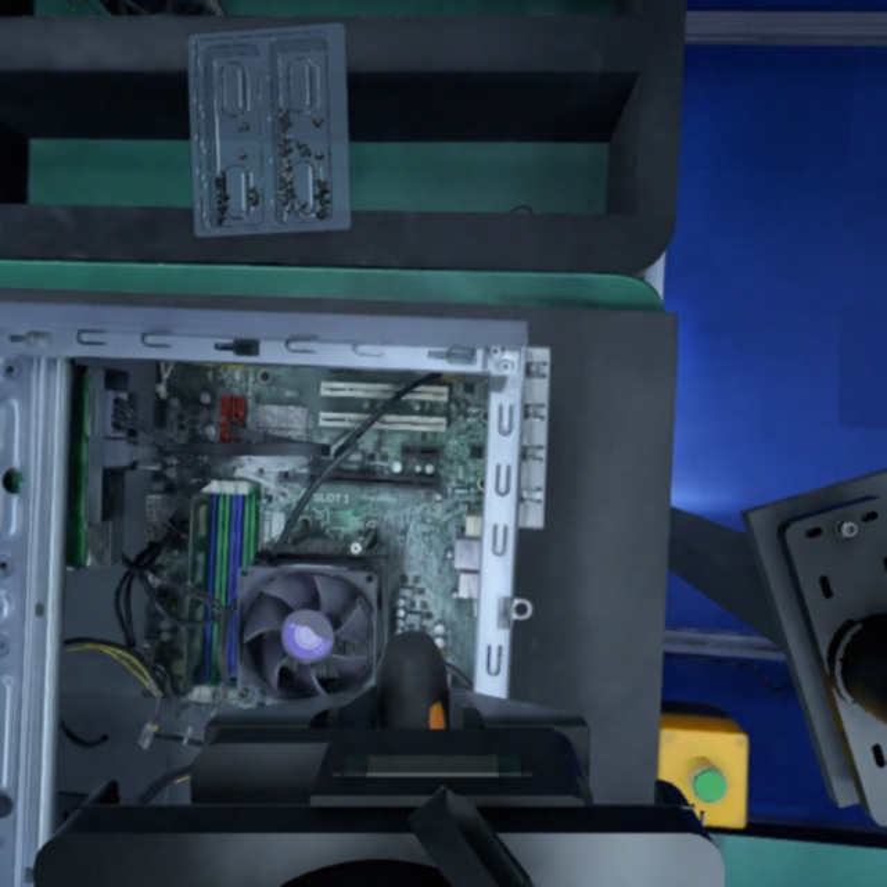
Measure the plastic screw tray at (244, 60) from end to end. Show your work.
True size: about 14.5 cm
Edges: (265, 27), (273, 233)
Apparent size = sqrt((273 - 265)^2 + (233 - 27)^2) = 206 px
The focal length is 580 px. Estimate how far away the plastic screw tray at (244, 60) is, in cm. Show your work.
Distance from the camera = focal length * true size / apparent size = 580 * 14.5 / 206 = 40.8 cm
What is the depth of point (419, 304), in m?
0.417
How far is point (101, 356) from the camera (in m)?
0.262
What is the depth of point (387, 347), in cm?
25.3
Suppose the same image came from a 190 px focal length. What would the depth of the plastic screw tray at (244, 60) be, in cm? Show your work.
Distance from the camera = focal length * true size / apparent size = 190 * 14.5 / 206 = 13.4 cm
